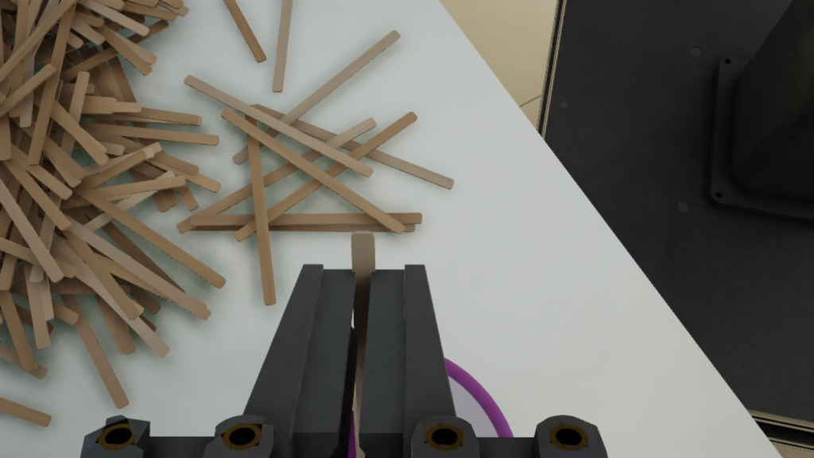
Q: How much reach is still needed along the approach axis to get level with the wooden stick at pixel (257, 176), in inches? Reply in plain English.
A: Only counting the approach direction, the wooden stick at pixel (257, 176) is forward of the fingertip plane by 7.5 inches.
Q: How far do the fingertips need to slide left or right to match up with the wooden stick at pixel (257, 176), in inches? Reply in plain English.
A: Measured sideways from the fingers, the position of the wooden stick at pixel (257, 176) is 2.4 inches left.
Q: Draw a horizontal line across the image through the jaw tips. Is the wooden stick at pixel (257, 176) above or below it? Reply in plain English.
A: The wooden stick at pixel (257, 176) appears above the jaw tips in the image.
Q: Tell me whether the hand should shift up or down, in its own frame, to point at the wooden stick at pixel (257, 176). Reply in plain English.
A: To aim directly at the wooden stick at pixel (257, 176), the end effector must shift, in its own frame, down.
